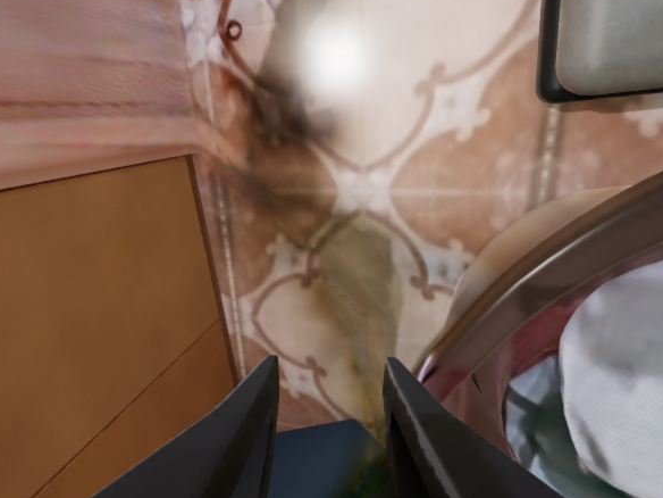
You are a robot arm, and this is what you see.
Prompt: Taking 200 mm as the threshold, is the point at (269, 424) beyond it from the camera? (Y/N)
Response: N.

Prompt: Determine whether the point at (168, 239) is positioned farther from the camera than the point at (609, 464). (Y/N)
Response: Y.

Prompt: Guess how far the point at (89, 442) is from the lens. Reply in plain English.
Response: The distance between the lens and the point at (89, 442) is 561 mm.

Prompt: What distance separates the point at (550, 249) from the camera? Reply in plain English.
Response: Seen from the camera, the point at (550, 249) lies at a depth of 310 mm.

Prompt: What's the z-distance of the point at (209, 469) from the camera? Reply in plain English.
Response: The point at (209, 469) appears at a camera distance of 59 mm.

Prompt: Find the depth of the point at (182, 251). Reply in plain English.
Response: The camera sees the point at (182, 251) at a depth of 771 mm.

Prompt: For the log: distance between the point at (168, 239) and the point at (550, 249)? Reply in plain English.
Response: The segment joining the point at (168, 239) and the point at (550, 249) has a length of 633 mm.

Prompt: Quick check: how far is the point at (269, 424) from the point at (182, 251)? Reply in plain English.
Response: Measured in 3D, the distance from the point at (269, 424) to the point at (182, 251) is 726 mm.

